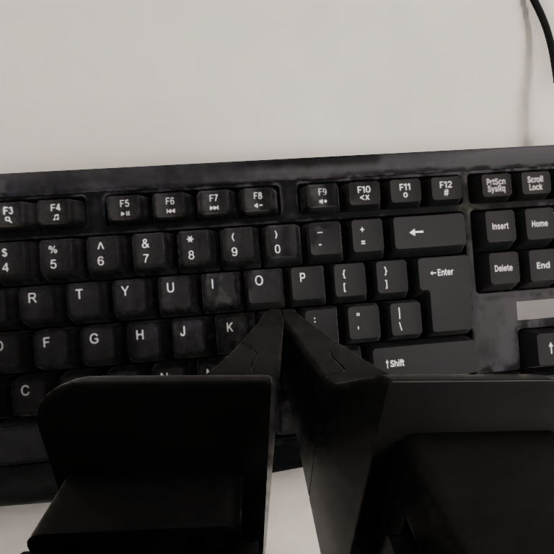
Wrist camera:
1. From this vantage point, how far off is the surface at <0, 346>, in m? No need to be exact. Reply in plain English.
Measured from the camera, the surface at <0, 346> is 0.12 m away.
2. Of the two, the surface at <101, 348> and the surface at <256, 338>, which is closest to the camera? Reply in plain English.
Looking at the surface at <101, 348> and the surface at <256, 338>, the camera sits closer to the surface at <256, 338>.
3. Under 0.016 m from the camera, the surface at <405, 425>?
No
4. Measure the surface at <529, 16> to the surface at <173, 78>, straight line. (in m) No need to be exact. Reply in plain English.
The distance from the surface at <529, 16> to the surface at <173, 78> is 0.21 m.
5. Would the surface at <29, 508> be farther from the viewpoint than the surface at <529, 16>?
No
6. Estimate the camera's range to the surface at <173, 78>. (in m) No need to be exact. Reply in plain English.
The depth of the surface at <173, 78> is 0.15 m.
